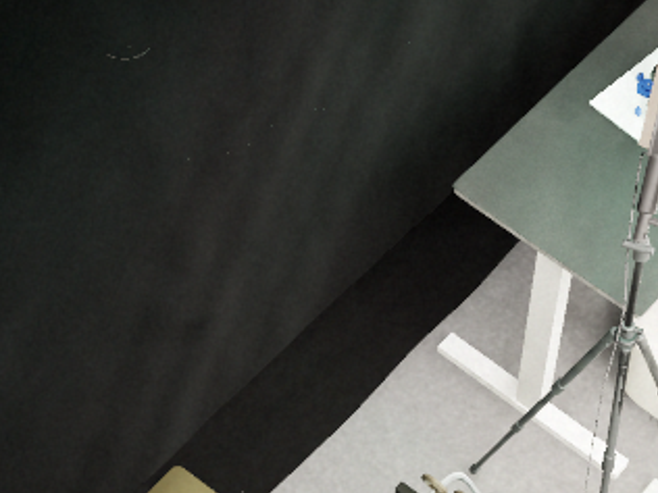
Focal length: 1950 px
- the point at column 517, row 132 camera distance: 5.03 meters
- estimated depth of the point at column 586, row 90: 5.11 meters
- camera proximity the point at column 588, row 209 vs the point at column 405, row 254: the point at column 588, row 209
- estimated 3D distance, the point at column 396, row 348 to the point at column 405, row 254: 0.33 meters
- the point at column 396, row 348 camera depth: 5.67 meters
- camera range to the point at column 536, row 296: 5.08 meters
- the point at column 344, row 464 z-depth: 5.46 meters
